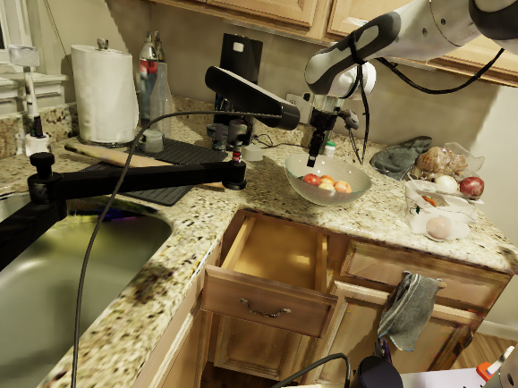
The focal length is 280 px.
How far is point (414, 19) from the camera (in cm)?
47.8
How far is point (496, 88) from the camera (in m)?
1.234
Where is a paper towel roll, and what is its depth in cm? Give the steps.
Pixel: (103, 79)
Endpoints: (101, 51), (111, 144)
Size in pixels = √((111 − 101)² + (144 − 51)²) = 94 px
Physical size ≈ 28.9 cm
Distance = focal length × physical size ÷ size in pixels = 280 × 28.9 ÷ 94 = 86.1 cm
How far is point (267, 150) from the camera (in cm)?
124.3
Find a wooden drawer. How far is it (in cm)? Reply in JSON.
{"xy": [259, 291], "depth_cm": 63.8}
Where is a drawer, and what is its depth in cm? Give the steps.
Pixel: (387, 263)
Endpoints: (344, 257), (500, 292)
Size in pixels = √((500 − 344)² + (292 − 257)²) = 160 px
Physical size ≈ 49.5 cm
Distance = focal length × physical size ÷ size in pixels = 280 × 49.5 ÷ 160 = 86.6 cm
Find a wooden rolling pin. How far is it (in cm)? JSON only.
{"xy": [106, 153], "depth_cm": 79.2}
